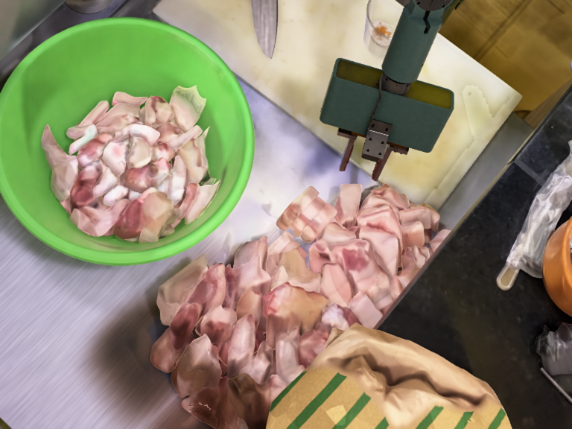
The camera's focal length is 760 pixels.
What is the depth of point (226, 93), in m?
1.006
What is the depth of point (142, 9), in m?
1.156
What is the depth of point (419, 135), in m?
0.964
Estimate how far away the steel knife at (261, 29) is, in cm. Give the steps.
Real span ≈ 3.4 cm
Edge pixels: (254, 29), (276, 29)
Span in pixels = 276 - 254 = 22 px
Distance from the camera = focal length * real span / span in pixels = 760 * 3.4 / 22 = 117.5 cm
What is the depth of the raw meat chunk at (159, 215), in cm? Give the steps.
Real span ≈ 6.4 cm
Edge pixels: (159, 239), (160, 191)
Span in pixels = sqrt((160 - 159)^2 + (239 - 191)^2) = 48 px
Distance from the camera = focal length * real span / span in pixels = 760 * 6.4 / 48 = 101.3 cm
